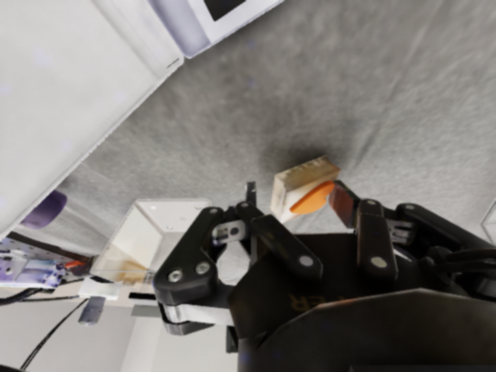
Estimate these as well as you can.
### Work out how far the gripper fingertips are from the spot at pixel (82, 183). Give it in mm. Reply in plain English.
205 mm away.

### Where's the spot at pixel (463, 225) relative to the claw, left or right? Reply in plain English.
Right for the spot at pixel (463, 225).

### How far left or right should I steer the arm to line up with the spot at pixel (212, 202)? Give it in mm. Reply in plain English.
78 mm left, approximately.

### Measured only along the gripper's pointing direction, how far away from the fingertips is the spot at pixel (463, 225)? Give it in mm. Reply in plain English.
Around 61 mm to go.

